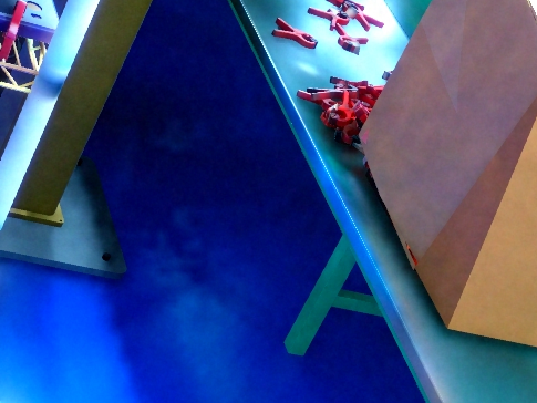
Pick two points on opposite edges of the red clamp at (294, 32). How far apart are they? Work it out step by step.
Physical size: about 7.6 cm
Opposite edges: (281, 28), (317, 41)
Apparent size = sqrt((317 - 281)^2 + (41 - 28)^2) = 38 px
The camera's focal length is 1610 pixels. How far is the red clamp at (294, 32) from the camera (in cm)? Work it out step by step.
Depth = focal length * physical size / apparent size = 1610 * 7.6 / 38 = 322.0 cm
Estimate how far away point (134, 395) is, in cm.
301.0
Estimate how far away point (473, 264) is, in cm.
229.0
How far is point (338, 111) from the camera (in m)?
2.739
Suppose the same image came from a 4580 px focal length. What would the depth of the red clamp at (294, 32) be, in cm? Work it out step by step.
Depth = focal length * physical size / apparent size = 4580 * 7.6 / 38 = 916.0 cm
